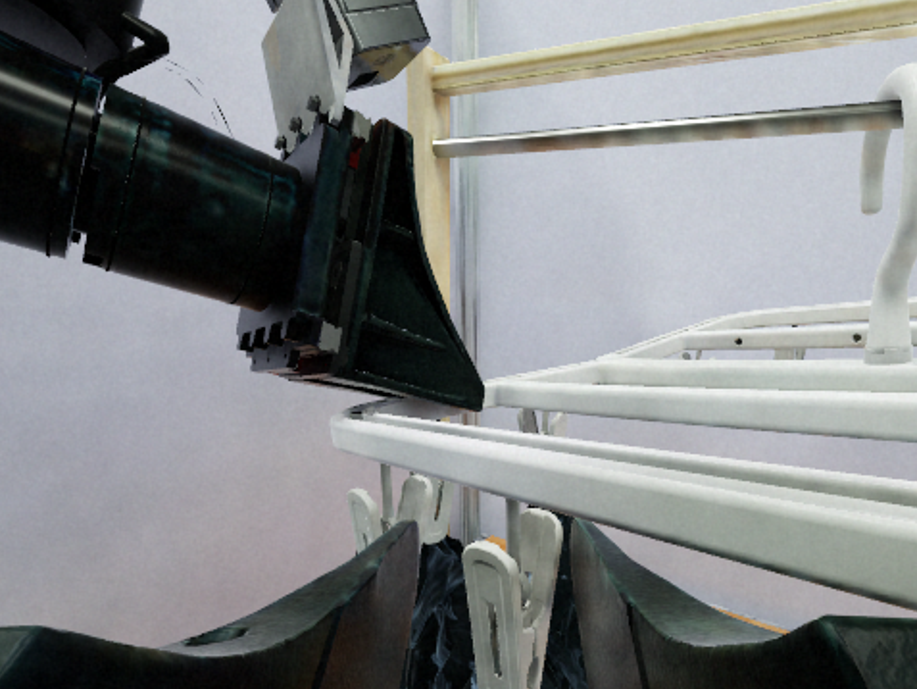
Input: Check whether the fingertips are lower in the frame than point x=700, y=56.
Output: Yep.
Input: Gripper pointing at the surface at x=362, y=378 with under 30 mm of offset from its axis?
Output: Nope
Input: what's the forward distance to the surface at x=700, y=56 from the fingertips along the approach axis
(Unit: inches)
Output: Looks like 7.2 in.
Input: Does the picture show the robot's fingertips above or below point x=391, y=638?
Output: The robot's fingertips appear above point x=391, y=638 in the picture.
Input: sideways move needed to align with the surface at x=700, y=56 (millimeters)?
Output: 87 mm to the right.
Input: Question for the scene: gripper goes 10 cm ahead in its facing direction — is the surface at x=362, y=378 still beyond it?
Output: Nope
